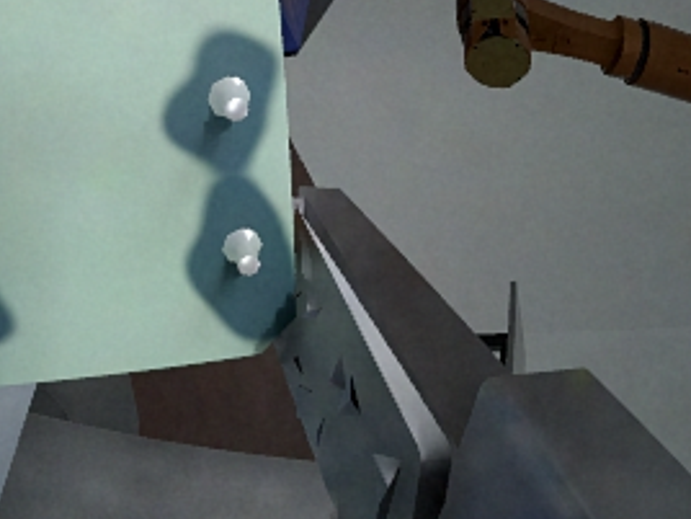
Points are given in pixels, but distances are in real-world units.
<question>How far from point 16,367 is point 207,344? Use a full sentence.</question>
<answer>In the real scene, point 207,344 and point 16,367 are separated by 0.7 inches, point to point.</answer>
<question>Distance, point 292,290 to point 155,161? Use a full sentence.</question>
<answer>The direct distance between point 292,290 and point 155,161 works out to 0.7 inches.</answer>
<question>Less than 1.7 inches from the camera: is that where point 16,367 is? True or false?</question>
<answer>False</answer>
